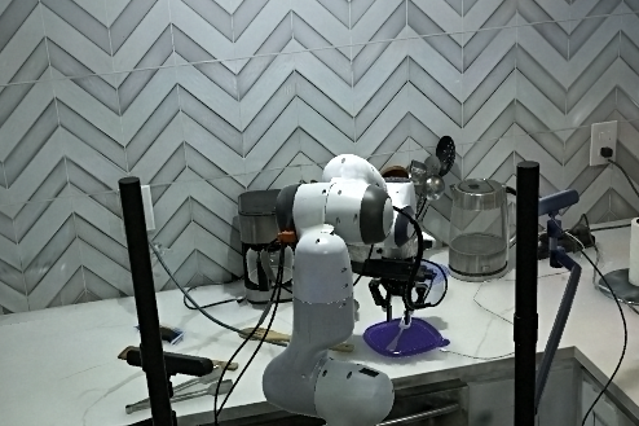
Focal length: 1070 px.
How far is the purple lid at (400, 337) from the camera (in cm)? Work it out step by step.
Actual size ≈ 17.5 cm
Opposite edges: (367, 344), (438, 330)
Size in the image = √((438 − 367)² + (344 − 330)²) = 72 px
Depth = focal length × actual size / size in the image = 1070 × 17.5 / 72 = 260.1 cm
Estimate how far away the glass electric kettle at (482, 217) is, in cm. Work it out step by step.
Actual size ≈ 24.4 cm
Opposite edges: (482, 179), (482, 273)
Size in the image = 273 − 179 = 94 px
Depth = focal length × actual size / size in the image = 1070 × 24.4 / 94 = 277.7 cm
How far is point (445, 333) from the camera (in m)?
2.539
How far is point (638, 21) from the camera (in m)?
2.864
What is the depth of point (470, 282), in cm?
278.2
